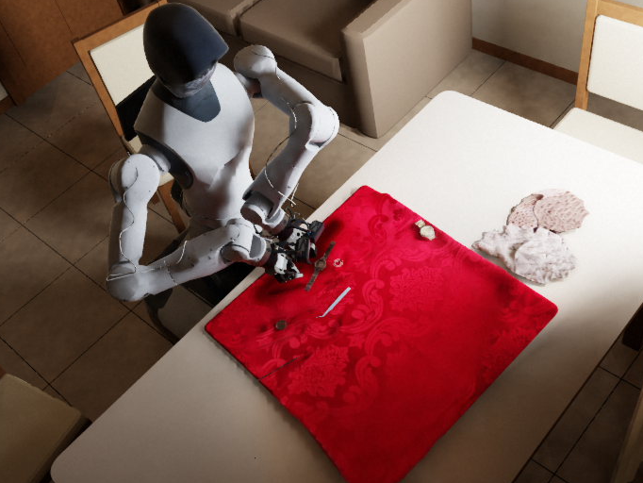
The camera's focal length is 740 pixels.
How big is the pale rough flat slab at pixel (x=529, y=249) along its longest side (m)? No need to be exact.
about 0.3 meters
Judging from the image, how far is the red damask tablecloth at pixel (x=445, y=294) from the pinkish brown pitted slab at pixel (x=546, y=208) (m)? No need to be exact.
about 0.4 meters
For this image, determine the depth of the pale rough flat slab at pixel (x=529, y=249). Report lengths in m. No need to be exact.
about 2.2 meters
